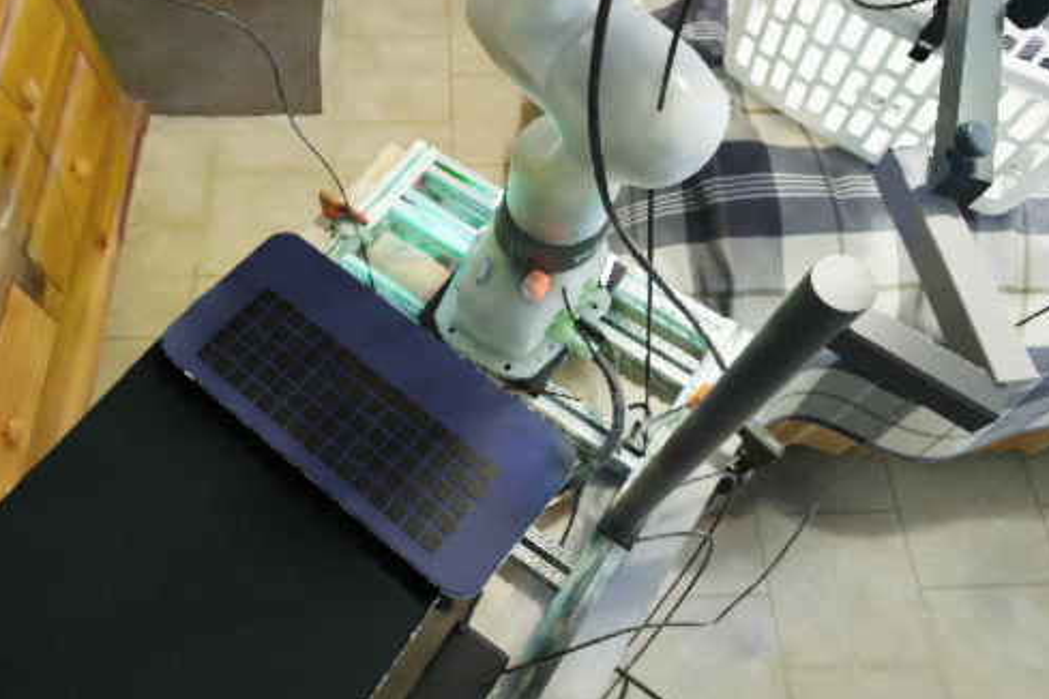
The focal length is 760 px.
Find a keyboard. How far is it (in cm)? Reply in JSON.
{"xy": [483, 481], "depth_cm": 65.0}
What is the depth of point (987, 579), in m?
1.552
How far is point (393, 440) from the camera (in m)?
0.661
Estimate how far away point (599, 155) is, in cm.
49.1
